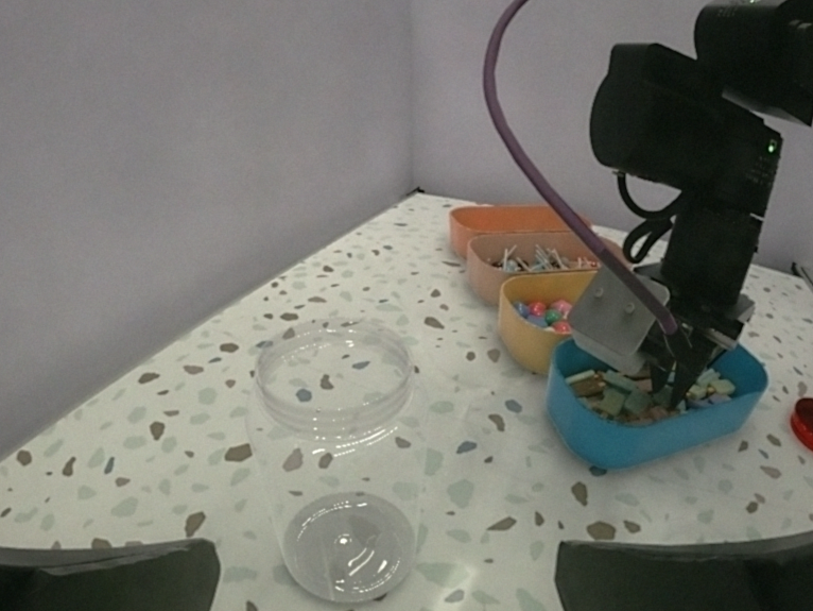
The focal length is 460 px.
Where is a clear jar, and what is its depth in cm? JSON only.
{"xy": [329, 477], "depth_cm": 14.1}
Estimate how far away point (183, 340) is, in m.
0.406
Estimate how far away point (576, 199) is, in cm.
72.5
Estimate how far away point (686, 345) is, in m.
0.165
